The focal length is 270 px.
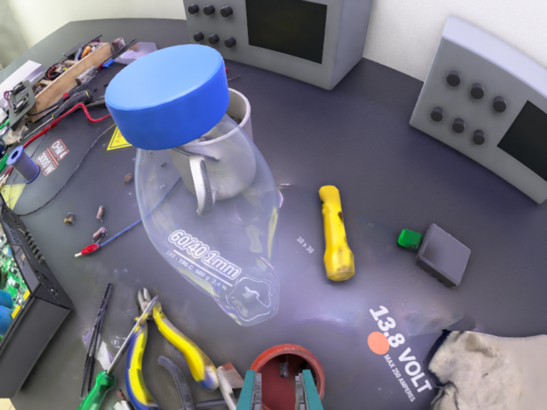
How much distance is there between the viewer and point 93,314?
0.22 meters

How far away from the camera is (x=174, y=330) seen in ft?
0.68

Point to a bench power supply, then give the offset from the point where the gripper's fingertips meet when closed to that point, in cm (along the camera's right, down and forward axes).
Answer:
[503, 115], offset (28.9, -21.1, 11.9)

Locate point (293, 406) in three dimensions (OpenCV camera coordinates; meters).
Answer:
(0.015, 0.151, 0.163)

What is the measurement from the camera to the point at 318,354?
0.669 ft

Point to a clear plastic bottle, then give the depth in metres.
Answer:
[209, 208], 0.067 metres

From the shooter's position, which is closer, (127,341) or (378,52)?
(127,341)

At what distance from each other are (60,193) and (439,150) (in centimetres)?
54.3

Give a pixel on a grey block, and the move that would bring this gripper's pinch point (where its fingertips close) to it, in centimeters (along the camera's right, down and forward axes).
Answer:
(443, 255), offset (16.9, -4.7, 11.2)

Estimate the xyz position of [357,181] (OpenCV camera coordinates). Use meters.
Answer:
(0.097, -0.027, 0.299)

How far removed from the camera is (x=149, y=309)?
206 millimetres

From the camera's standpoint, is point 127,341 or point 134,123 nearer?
point 134,123

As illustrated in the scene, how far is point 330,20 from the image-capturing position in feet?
0.97

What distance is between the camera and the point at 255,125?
1.151 feet

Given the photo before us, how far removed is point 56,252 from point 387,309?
1.235ft

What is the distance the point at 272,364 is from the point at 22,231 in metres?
0.34

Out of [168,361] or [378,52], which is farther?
[378,52]

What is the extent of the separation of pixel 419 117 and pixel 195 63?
14.54 inches

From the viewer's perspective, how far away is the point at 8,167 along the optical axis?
341 mm

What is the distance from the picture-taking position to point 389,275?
0.24m
